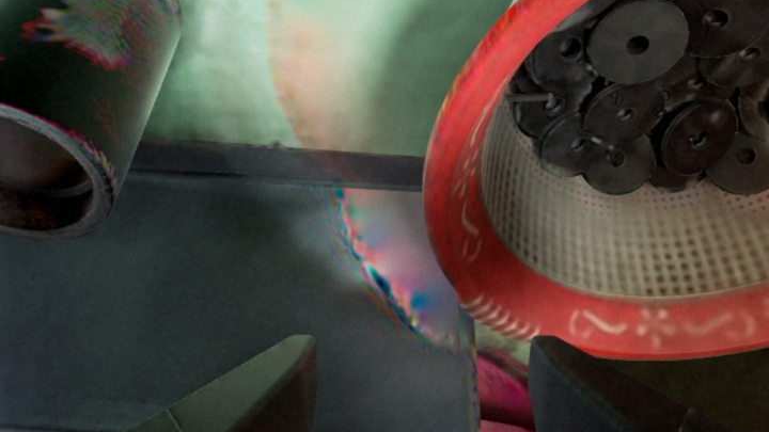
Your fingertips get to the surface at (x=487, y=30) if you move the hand 2.6 centimeters right, 3.0 centimeters up and 15.6 centimeters forward.
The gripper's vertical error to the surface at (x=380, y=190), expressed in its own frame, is 4.5 centimeters down.
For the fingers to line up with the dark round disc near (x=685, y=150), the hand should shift 10.2 centimeters right.
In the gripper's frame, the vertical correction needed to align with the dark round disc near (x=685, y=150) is 1.3 centimeters down.
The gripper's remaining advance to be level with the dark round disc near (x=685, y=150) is 14.3 centimeters.
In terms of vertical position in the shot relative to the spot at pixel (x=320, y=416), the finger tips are further up.
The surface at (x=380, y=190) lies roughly 18.8 centimeters from the fingertips.
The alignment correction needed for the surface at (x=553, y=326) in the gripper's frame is 5.1 centimeters right and 6.9 centimeters down.
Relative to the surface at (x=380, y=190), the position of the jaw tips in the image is lower.
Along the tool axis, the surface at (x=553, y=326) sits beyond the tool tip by 10.9 centimeters.
